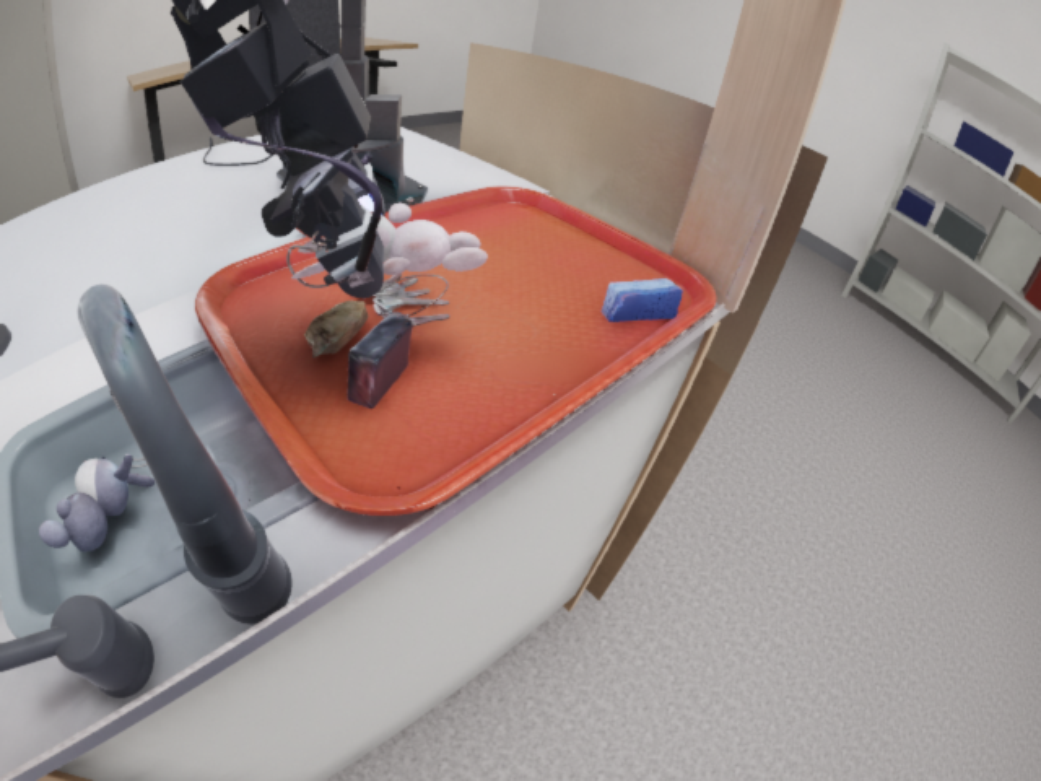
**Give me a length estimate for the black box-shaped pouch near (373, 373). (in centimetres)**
6.3 cm

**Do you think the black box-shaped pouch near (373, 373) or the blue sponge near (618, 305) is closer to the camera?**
the black box-shaped pouch

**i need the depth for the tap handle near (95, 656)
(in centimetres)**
13.4 cm

